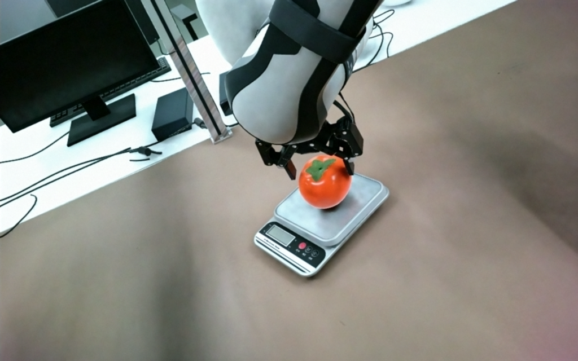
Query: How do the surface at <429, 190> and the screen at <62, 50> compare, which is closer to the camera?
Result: the surface at <429, 190>
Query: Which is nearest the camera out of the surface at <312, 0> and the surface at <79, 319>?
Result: the surface at <312, 0>
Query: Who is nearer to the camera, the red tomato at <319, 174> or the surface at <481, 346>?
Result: the surface at <481, 346>
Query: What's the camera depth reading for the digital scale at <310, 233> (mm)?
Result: 704 millimetres
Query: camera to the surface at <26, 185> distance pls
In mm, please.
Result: 1237 millimetres
